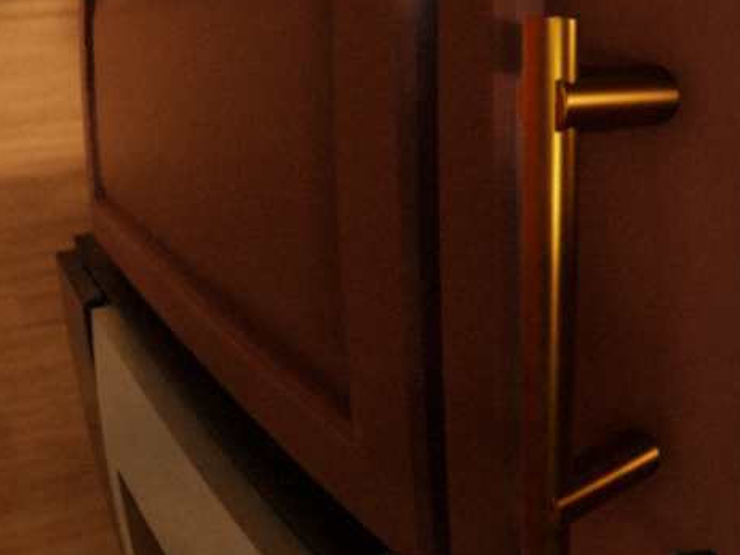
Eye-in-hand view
Query: For the surface at column 246, row 314 and the surface at column 728, row 501, which is farther from the camera? Reply in plain English.
Result: The surface at column 246, row 314, it's more distant.
Query: Relative to the camera, is the surface at column 246, row 77 farther off than the surface at column 624, row 202? Answer yes or no.
Result: Yes.
Query: what is distance between the surface at column 246, row 77 and the surface at column 475, row 536
(Unit: cm) Reply in plain English.
Result: Close to 20.1 centimeters.
Query: Given 10 centimeters, is the surface at column 363, row 432 nearer the camera than that? Answer yes or no.
Result: No.
Query: What is the depth value of the surface at column 475, row 536? (Unit: cm) Reply in plain English.
Result: 22.6 centimeters.
